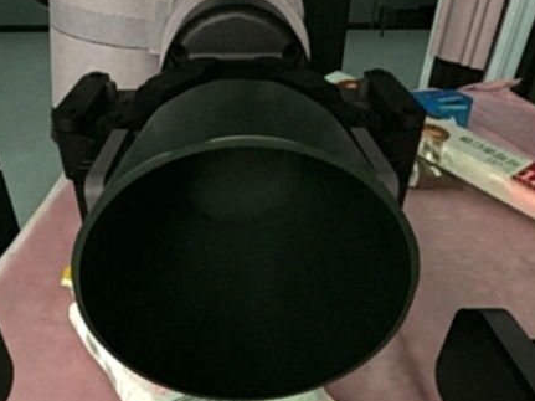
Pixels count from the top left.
left or right to line up w/ the spot at <140, 238>? Reply in plain English. Answer: Left, judging by the image.
How far does the spot at <140, 238> lie from the point of view of this shot? I need it in centimeters. Reply in plain English. Answer: About 14 centimetres from the camera.
